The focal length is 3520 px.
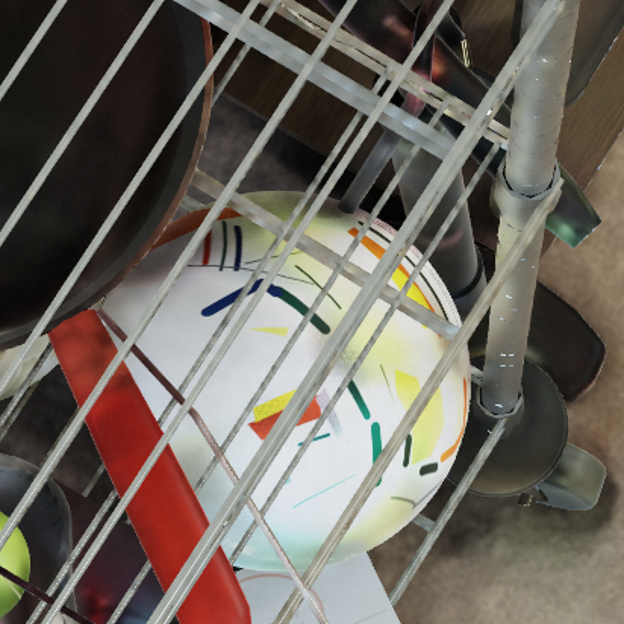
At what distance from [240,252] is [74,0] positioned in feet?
0.947

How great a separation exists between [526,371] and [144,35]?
22.91 inches

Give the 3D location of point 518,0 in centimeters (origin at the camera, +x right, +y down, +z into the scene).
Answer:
(10.7, -16.1, 182.2)

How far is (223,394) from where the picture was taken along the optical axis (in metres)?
1.818

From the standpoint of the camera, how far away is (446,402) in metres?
1.865

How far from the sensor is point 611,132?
7.371ft

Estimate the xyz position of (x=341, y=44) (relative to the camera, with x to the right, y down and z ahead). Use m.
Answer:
(0.013, -0.122, 1.605)

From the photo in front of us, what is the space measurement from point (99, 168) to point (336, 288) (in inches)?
11.48

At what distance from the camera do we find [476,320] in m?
1.565

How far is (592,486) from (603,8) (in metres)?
0.368

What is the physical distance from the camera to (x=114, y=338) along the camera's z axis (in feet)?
6.114

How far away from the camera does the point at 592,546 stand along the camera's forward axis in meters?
2.198

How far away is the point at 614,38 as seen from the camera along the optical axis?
1895 mm

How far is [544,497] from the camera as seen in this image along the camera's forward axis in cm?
215.8

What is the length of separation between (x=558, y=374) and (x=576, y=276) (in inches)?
2.94

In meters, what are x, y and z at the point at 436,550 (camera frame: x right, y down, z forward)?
(0.078, 0.149, 2.201)

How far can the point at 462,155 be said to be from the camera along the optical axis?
50.38 inches
